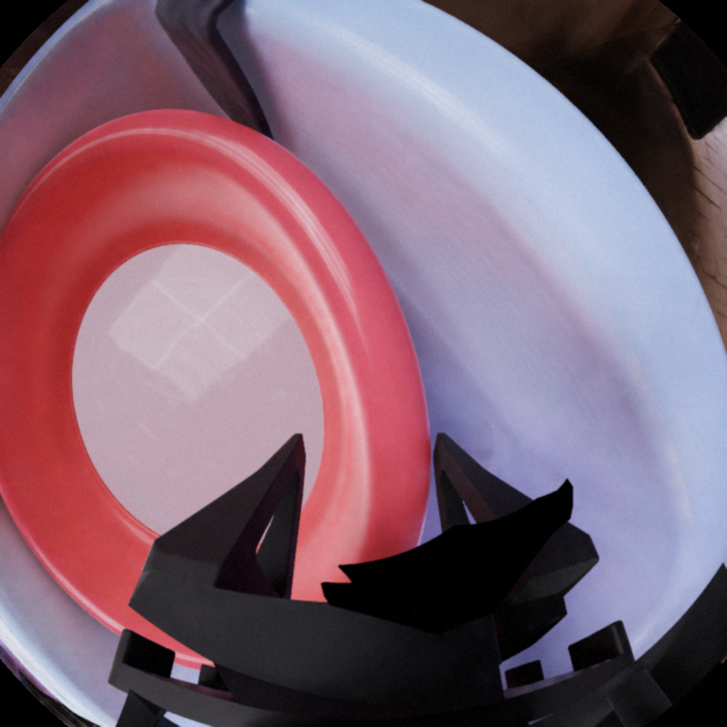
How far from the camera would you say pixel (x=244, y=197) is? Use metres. 0.119m.
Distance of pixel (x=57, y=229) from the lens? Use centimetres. 14.6cm.
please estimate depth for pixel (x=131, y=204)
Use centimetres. 16.3cm.
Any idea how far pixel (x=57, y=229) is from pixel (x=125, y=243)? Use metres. 0.062m.
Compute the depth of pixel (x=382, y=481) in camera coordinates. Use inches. 4.4in.
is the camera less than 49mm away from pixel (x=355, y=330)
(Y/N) N.
